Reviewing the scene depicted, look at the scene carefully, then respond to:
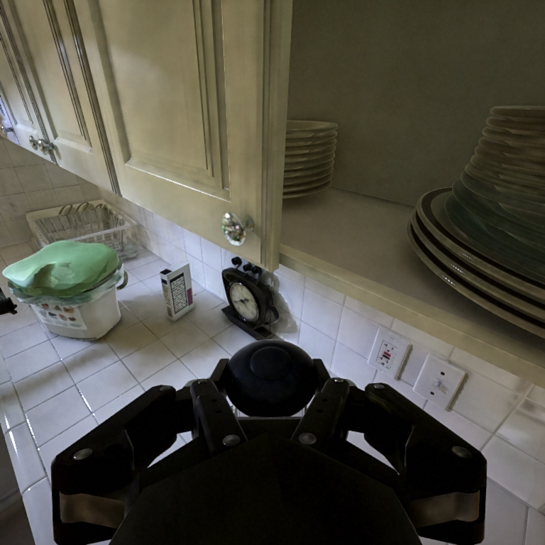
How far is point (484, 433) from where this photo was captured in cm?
53.7

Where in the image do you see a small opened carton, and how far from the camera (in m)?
[178, 282], 0.888 m

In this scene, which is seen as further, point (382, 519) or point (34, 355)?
point (34, 355)

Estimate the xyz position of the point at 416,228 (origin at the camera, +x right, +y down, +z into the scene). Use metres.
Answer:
(0.144, -0.044, 0.283)

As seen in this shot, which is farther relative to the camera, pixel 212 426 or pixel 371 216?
pixel 371 216

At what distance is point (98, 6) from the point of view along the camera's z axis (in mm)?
354

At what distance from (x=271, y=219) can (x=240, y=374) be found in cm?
16.1

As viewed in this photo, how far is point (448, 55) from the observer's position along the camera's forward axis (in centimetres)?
37.1

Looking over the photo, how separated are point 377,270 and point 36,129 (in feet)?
2.98

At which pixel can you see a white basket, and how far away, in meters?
(87, 312), 0.768 meters

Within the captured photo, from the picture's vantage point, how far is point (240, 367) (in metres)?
0.17

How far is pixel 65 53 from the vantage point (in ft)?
1.49

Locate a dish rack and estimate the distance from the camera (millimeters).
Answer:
(110, 223), 1416 millimeters

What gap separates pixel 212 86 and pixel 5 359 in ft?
3.09

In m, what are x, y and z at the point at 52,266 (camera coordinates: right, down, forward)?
(-0.572, -0.016, 0.737)

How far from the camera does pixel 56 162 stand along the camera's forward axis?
733mm

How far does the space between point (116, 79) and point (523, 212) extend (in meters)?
0.49

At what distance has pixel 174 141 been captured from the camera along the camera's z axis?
0.34m

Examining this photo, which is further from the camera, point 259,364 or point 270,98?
point 270,98

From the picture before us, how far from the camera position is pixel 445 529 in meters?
0.09
